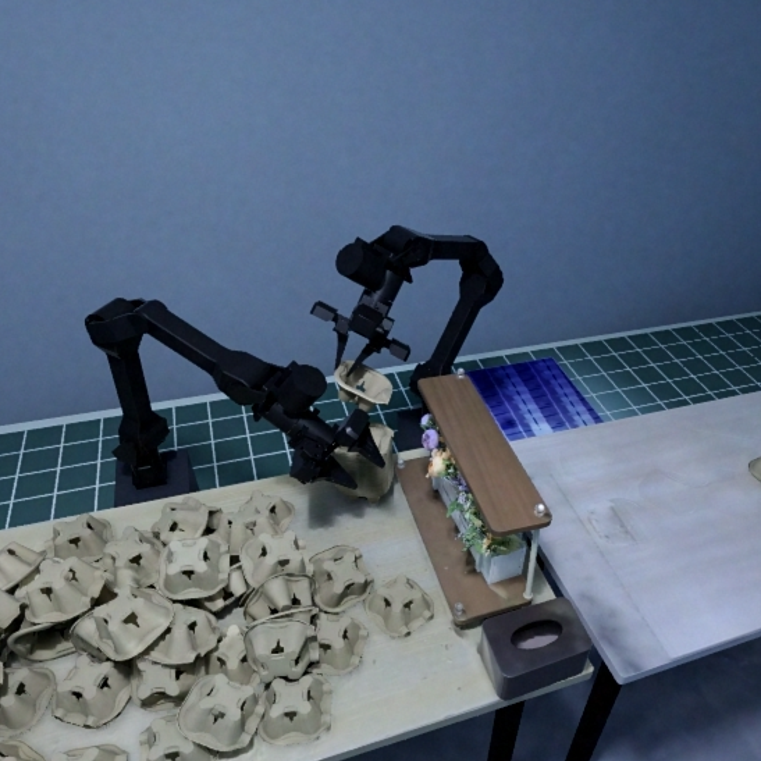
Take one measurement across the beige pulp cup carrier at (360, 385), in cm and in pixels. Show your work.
Actual size ≈ 10.8 cm
Edge pixels: (334, 374), (389, 398)
Size in pixels = sqrt((389 - 334)^2 + (398 - 374)^2) = 60 px
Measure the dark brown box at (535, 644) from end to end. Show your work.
Actual size ≈ 17.1 cm
Edge pixels: (484, 664), (584, 627)
Size in pixels = sqrt((584 - 484)^2 + (664 - 627)^2) = 107 px
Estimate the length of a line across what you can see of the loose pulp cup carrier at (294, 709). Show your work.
Actual size ≈ 10.0 cm
Edge pixels: (264, 709), (331, 709)
Size in pixels = 331 - 264 = 67 px
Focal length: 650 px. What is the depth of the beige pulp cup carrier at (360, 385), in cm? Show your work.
Depth = focal length * actual size / size in pixels = 650 * 10.8 / 60 = 117.0 cm
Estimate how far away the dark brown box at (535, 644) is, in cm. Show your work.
Depth = focal length * actual size / size in pixels = 650 * 17.1 / 107 = 103.9 cm
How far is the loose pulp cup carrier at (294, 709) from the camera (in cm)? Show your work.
Depth = focal length * actual size / size in pixels = 650 * 10.0 / 67 = 97.0 cm
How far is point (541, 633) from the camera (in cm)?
110.7
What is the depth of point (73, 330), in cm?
177.9
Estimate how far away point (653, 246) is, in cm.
226.1
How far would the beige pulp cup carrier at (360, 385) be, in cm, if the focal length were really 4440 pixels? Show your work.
Depth = focal length * actual size / size in pixels = 4440 * 10.8 / 60 = 799.2 cm
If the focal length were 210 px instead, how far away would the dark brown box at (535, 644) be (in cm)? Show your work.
Depth = focal length * actual size / size in pixels = 210 * 17.1 / 107 = 33.6 cm
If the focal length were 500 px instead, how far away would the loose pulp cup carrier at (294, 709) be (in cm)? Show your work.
Depth = focal length * actual size / size in pixels = 500 * 10.0 / 67 = 74.6 cm
